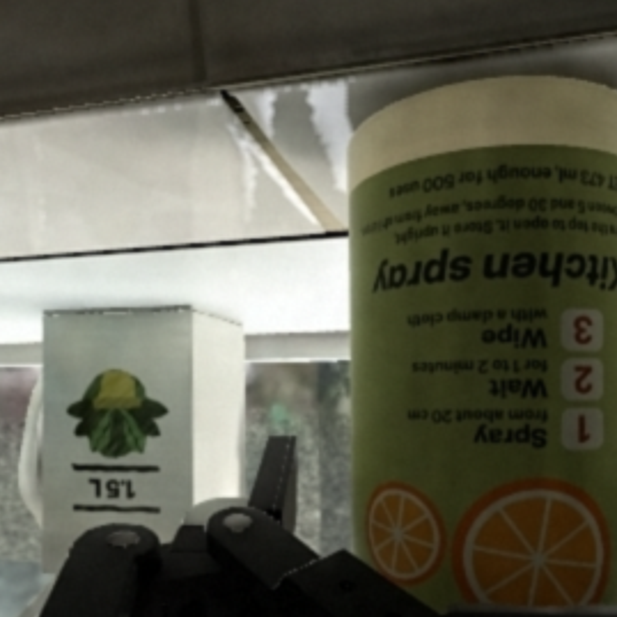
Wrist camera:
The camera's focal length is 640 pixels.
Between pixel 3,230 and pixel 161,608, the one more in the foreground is pixel 161,608.
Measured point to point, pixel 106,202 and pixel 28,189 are 22 mm apart.
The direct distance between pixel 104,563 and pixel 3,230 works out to 185 mm.
